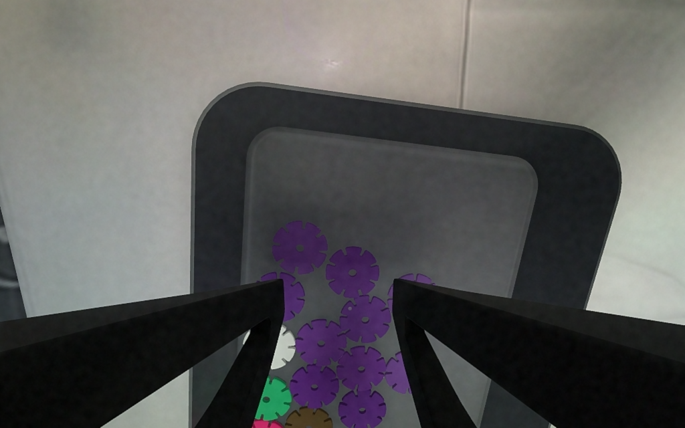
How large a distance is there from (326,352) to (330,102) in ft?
0.47

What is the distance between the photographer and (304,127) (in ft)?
0.36

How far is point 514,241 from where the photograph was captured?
0.13 meters

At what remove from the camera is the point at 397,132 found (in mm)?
106

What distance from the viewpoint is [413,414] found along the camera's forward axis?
14.4cm

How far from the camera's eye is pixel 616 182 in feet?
0.30

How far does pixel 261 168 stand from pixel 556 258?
168 millimetres

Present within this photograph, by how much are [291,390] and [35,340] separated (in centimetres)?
15.9

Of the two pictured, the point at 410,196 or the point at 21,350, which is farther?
the point at 410,196

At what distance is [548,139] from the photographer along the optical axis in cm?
9.7

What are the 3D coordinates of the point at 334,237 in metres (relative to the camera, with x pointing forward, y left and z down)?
(0.124, 0.005, 0.014)

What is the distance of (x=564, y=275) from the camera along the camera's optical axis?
0.11 metres

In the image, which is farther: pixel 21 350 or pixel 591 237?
pixel 591 237

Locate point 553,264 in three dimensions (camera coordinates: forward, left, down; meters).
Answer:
(0.112, -0.114, 0.027)

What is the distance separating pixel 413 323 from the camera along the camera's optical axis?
62 millimetres

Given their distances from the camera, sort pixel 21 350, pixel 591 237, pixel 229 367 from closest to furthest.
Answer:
pixel 21 350
pixel 591 237
pixel 229 367

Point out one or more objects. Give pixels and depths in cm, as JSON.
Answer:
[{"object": "dark grey storage tray", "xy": [470, 234], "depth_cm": 12.7}, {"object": "purple snowflake block", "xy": [365, 374], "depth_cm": 13.6}]

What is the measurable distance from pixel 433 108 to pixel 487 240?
3.57 inches
